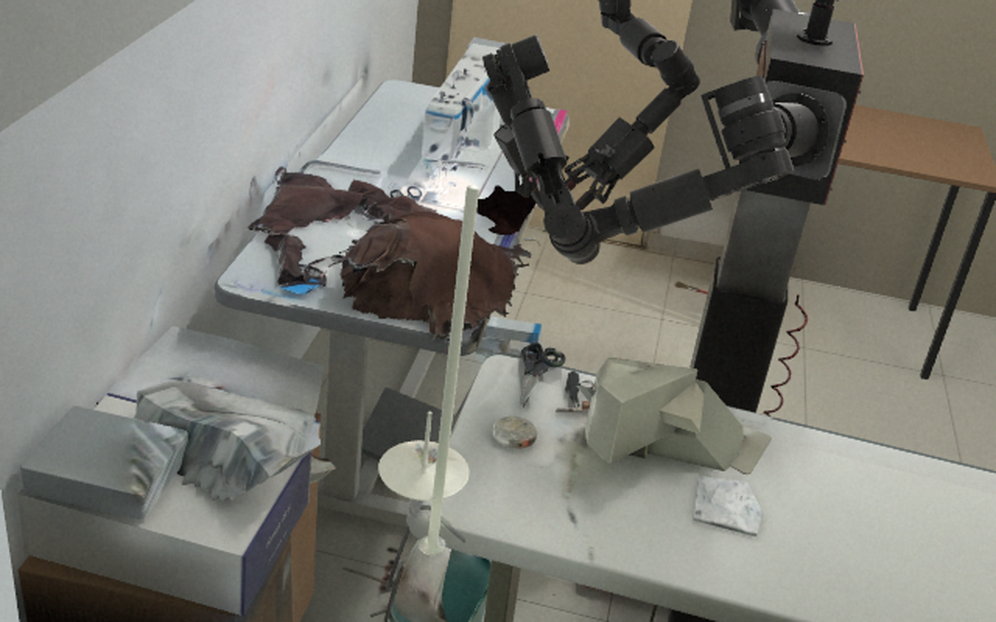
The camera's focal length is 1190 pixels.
the brown garment near (385, 249) camera range = 2.31 m
the grey rectangular case physical width = 0.22 m
measured depth of the grey rectangular case = 1.96 m
